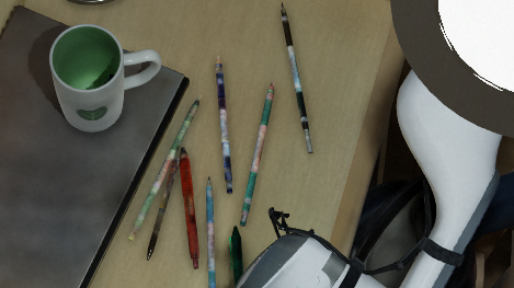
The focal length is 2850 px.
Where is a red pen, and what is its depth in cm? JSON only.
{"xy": [189, 217], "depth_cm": 337.2}
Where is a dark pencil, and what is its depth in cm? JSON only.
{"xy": [169, 186], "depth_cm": 338.9}
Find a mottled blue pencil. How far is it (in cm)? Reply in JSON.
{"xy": [209, 189], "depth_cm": 338.7}
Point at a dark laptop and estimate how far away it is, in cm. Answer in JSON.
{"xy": [9, 206], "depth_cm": 336.2}
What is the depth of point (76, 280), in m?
3.333
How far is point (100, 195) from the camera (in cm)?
336.9
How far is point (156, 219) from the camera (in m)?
3.379
